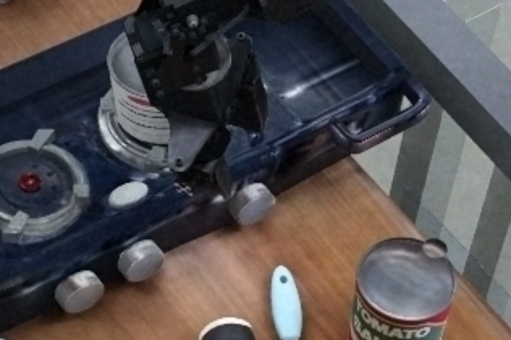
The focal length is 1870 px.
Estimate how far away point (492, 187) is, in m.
1.86
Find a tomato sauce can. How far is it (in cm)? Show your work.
Location: (405, 332)
Edges: (352, 301), (449, 313)
Size in the image = sqrt((449 - 352)^2 + (313 - 301)^2) = 98 px
Physical size: about 6.1 cm
Distance from the camera = focal length * physical size / size in the image = 1870 * 6.1 / 98 = 116.4 cm
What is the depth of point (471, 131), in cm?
137.8
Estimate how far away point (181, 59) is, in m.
1.03
